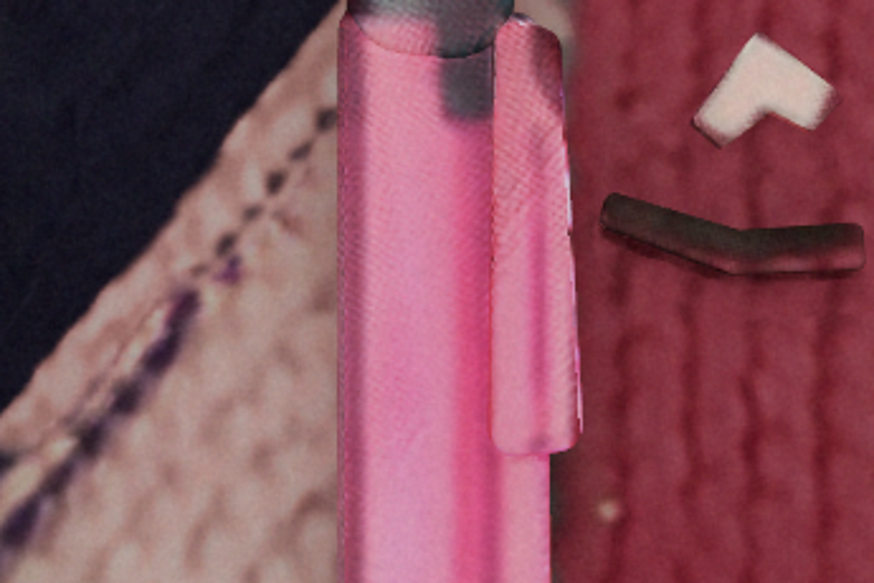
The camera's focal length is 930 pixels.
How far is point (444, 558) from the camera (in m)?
0.071
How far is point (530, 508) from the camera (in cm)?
7.2
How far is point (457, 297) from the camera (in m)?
0.074
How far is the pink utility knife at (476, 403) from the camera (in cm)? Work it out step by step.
Physical size: about 1.9 cm
Edges: (336, 403), (582, 403)
Apparent size = 582 - 336 = 246 px
Distance from the camera = focal length * physical size / apparent size = 930 * 1.9 / 246 = 7.2 cm
